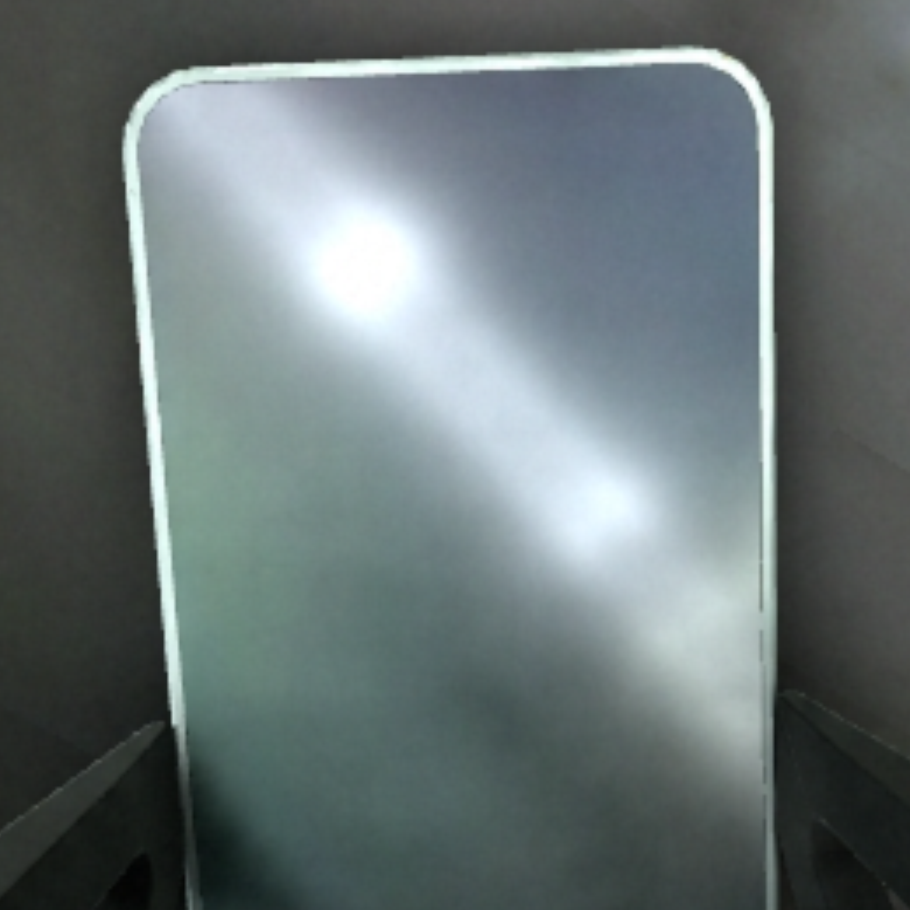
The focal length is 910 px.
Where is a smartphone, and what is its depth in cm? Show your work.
Position in the image: (397, 789)
Edges: (161, 606), (776, 601)
Span in pixels = sqrt((776 - 161)^2 + (606 - 601)^2) = 615 px
Physical span ≈ 7.2 cm
Depth = focal length * physical span / span in pixels = 910 * 7.2 / 615 = 10.7 cm
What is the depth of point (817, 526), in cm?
12.6
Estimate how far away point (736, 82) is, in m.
0.101
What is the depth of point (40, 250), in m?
0.120
